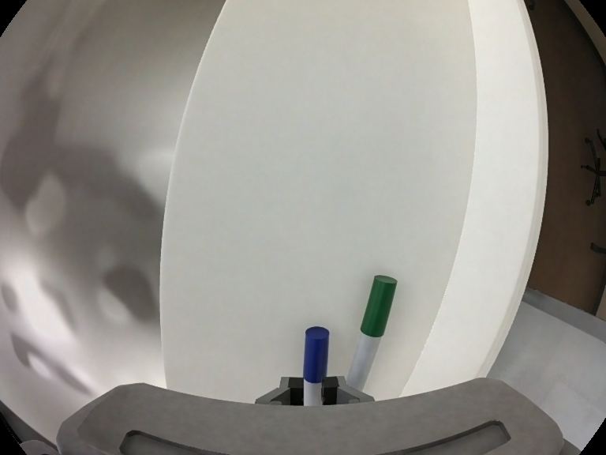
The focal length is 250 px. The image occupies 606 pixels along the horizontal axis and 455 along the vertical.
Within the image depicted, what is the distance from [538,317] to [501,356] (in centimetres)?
11.6

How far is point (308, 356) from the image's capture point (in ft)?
0.516

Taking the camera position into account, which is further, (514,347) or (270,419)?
(514,347)

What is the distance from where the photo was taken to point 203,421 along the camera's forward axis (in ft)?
0.237

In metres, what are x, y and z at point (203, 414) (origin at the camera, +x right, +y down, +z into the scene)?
(-0.042, 0.079, 0.077)

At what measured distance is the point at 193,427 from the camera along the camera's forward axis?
6.7 centimetres

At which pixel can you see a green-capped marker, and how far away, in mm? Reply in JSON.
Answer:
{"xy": [368, 343], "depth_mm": 161}

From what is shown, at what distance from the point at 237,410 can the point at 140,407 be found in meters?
0.045

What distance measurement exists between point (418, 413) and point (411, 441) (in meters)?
0.019

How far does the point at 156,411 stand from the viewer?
0.071 m

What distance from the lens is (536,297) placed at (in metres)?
0.306

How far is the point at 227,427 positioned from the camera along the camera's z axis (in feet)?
0.233

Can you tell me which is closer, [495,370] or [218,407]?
[218,407]

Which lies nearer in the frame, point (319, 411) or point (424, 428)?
point (424, 428)

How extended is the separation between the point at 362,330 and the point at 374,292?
0.031 metres

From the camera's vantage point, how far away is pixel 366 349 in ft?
0.529

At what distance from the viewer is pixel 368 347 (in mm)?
161

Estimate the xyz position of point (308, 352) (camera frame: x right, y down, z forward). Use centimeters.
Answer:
(0.4, 8.8, 15.7)
